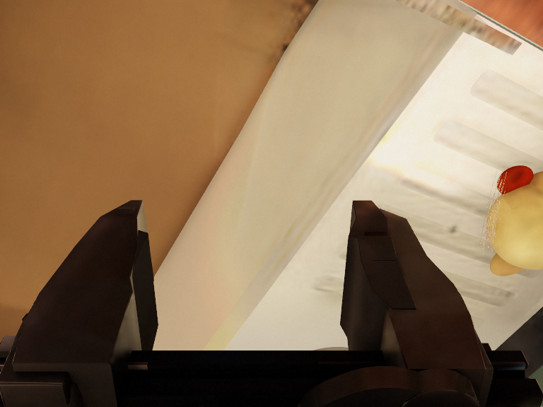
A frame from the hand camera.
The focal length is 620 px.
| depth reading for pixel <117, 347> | 0.098 meters |
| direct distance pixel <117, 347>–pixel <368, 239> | 0.053 meters |
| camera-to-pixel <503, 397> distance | 0.102 meters |
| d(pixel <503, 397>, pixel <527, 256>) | 0.111 meters |
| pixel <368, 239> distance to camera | 0.124 meters |
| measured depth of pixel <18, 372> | 0.094 meters |
